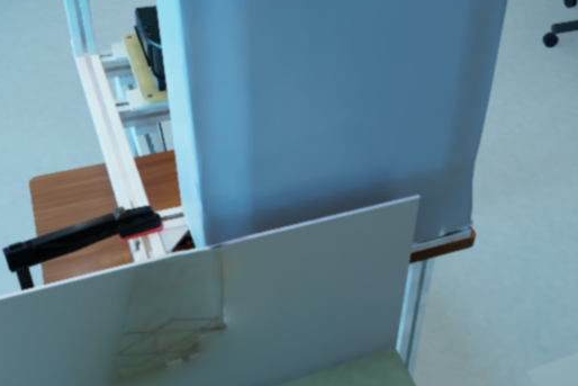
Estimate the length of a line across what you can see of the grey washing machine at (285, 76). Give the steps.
True size ≈ 39.7 cm
Edge pixels: (166, 87), (496, 57)
Size in the image = √((496 - 166)² + (87 - 57)²) = 331 px
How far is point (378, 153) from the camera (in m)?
0.979
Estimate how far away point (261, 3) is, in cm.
78.7
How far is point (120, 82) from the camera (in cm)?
143.1
